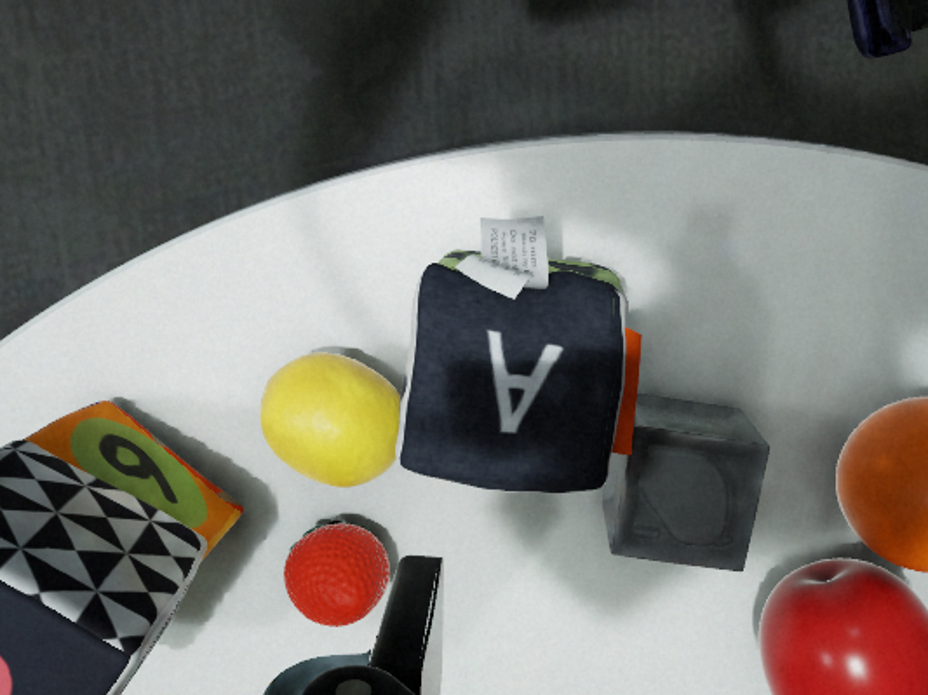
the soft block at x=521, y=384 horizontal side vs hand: Left.
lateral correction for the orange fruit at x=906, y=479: Right.
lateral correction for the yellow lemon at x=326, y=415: Left: 10.4 cm.
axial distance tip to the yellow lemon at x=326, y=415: 21.0 cm.
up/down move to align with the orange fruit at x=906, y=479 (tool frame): Down: 5.7 cm.
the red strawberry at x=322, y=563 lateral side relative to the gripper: Left.
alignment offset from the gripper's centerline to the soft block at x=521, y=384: Left: 2.9 cm, down: 1.4 cm.
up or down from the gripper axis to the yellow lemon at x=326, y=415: Down.
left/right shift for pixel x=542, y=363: Left: 2.2 cm.
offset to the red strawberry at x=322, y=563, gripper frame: Left: 11.1 cm, down: 10.1 cm, forward: 22.4 cm.
